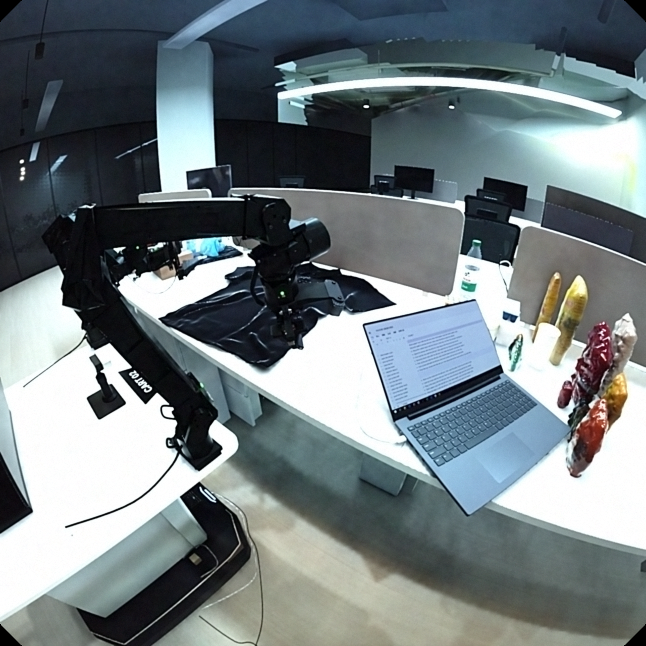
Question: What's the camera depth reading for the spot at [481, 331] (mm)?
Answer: approximately 697 millimeters

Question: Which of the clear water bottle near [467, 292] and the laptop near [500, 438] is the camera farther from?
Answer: the clear water bottle

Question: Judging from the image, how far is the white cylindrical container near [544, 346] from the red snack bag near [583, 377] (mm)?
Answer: approximately 141 millimeters

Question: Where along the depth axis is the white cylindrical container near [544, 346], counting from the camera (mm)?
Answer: approximately 653 millimeters

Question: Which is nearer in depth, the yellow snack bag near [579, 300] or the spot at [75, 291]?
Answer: the spot at [75, 291]

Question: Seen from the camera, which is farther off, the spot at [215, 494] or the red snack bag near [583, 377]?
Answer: the spot at [215, 494]

